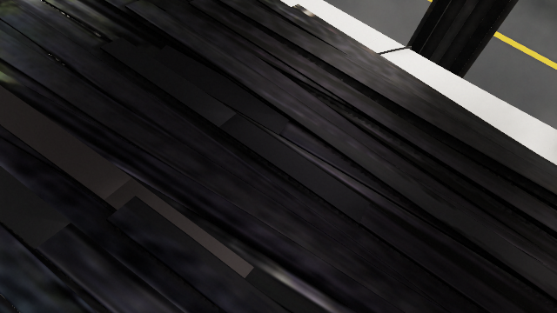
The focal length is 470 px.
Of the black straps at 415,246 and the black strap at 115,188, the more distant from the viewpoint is the black straps.
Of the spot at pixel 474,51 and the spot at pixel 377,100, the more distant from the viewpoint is the spot at pixel 474,51.
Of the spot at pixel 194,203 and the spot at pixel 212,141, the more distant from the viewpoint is the spot at pixel 212,141.
